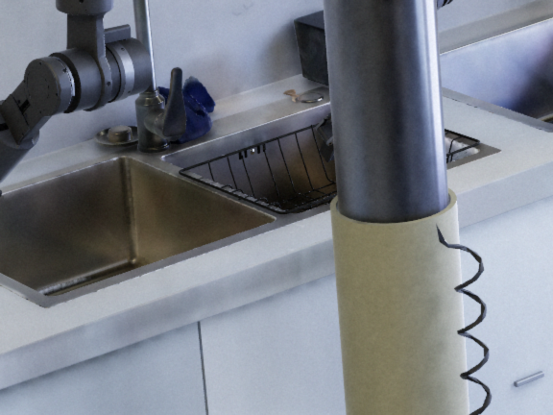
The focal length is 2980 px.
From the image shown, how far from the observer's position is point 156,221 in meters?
4.343

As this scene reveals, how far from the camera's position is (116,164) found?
171.69 inches

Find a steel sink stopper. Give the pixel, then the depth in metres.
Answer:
(128, 137), 4.407 metres

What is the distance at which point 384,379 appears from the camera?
3685mm

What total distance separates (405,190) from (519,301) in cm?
71.4

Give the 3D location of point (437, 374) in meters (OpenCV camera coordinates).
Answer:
(0.199, 0.206, 3.688)

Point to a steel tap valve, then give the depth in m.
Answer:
(164, 124), 4.302 m

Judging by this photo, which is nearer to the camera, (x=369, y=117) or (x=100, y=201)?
(x=369, y=117)

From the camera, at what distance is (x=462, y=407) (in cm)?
373.7

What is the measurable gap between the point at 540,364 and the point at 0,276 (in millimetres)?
846

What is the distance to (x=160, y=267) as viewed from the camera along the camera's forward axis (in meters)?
3.945

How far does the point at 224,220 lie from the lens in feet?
13.748

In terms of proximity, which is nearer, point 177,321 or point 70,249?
point 177,321

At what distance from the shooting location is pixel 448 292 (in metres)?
3.668

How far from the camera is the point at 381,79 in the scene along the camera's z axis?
3549 mm

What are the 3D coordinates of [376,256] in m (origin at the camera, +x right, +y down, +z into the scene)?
(0.122, 0.060, 3.625)

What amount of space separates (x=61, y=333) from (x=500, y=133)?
86.2 centimetres

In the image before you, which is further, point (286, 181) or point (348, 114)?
point (286, 181)

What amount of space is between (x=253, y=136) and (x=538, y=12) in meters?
0.650
